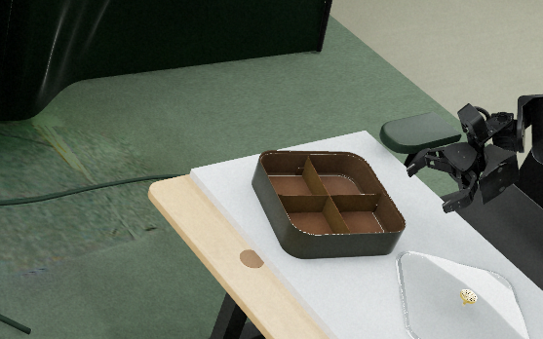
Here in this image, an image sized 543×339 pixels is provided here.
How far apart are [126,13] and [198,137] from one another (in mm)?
488

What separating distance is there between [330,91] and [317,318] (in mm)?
1960

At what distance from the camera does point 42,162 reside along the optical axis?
8.241ft

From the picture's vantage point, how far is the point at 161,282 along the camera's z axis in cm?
226.6

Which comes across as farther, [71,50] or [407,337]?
[71,50]

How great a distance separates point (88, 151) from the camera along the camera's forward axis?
2612 mm

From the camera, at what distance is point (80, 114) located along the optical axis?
9.024ft

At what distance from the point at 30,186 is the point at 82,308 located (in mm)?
470

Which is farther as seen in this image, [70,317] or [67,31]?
[67,31]

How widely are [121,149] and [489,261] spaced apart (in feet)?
4.376

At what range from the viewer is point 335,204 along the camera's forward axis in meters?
1.704

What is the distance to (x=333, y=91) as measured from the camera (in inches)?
132.20

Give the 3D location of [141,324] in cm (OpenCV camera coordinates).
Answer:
(-32.5, 39.0, 213.2)

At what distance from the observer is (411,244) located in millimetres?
1717

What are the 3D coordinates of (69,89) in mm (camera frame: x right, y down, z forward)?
(-680, -272, 2845)

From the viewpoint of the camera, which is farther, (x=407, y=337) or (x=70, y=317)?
(x=70, y=317)

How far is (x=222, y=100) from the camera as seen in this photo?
3.062m
